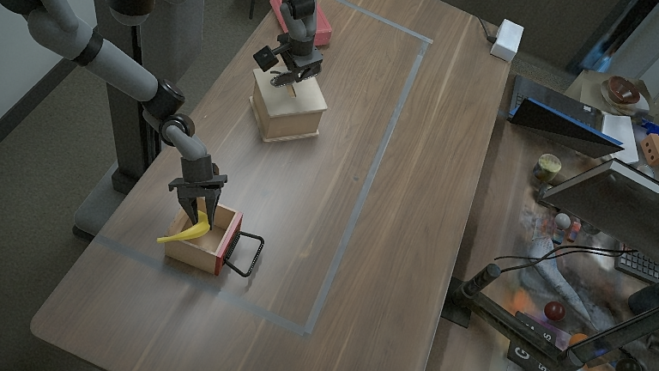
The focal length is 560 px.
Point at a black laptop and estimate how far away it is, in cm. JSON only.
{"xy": [530, 96], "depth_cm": 189.8}
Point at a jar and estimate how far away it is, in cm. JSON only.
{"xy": [546, 162], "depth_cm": 169.8}
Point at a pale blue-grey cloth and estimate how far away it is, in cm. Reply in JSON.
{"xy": [562, 289], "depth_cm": 149.3}
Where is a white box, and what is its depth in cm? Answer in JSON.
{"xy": [507, 36], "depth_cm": 178.2}
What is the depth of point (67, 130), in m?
2.303
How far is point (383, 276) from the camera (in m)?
1.269
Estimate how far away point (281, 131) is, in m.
1.389
